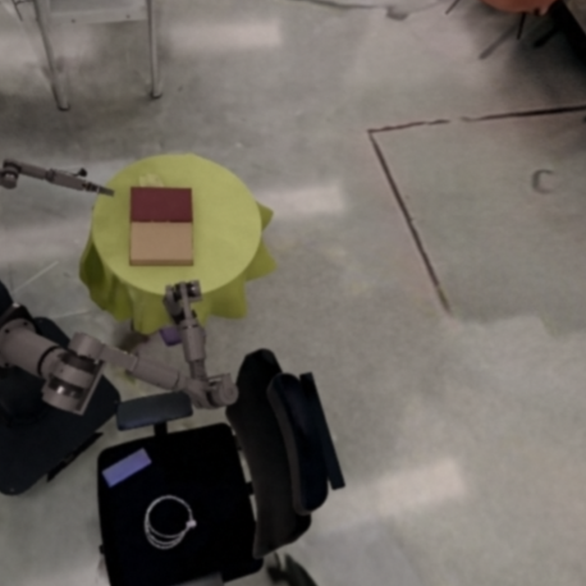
Distance between pixel (x=221, y=442) and the blue flat box located at (x=113, y=479) please -> 38 cm
From the camera, how far is the black office chair located at (x=230, y=534)? -> 201 cm
depth from camera for pixel (x=8, y=452) -> 219 cm
Checking: how far is the blue flat box located at (x=113, y=479) from my camera right now? -> 200 cm
Who's farther from the camera here, pixel (x=260, y=113) or the open book-shaped box located at (x=155, y=245)? -> pixel (x=260, y=113)
